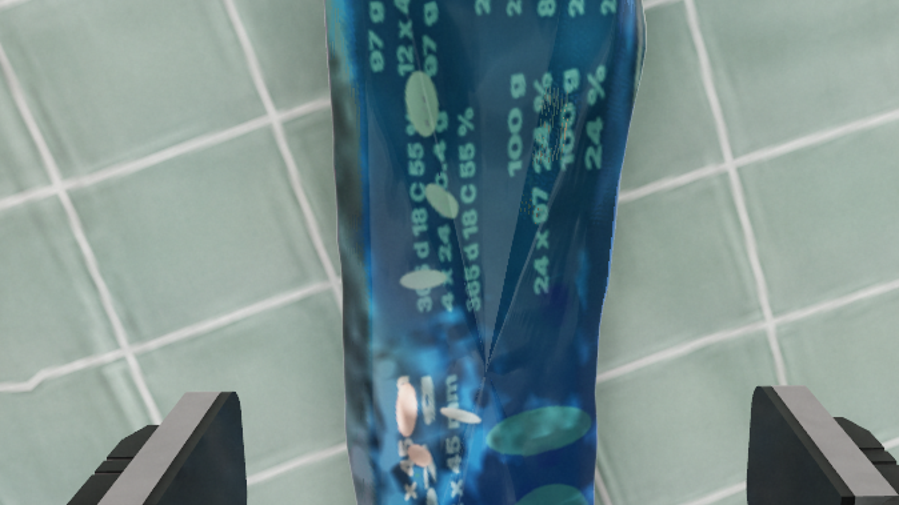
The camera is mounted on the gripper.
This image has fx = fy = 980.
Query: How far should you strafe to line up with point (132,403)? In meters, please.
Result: 0.082 m to the left
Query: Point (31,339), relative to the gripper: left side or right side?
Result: left
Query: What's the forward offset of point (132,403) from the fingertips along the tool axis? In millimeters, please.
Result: about 71 mm
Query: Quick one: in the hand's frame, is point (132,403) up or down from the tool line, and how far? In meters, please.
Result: 0.023 m down
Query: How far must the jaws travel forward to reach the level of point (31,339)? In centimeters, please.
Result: about 7.1 cm
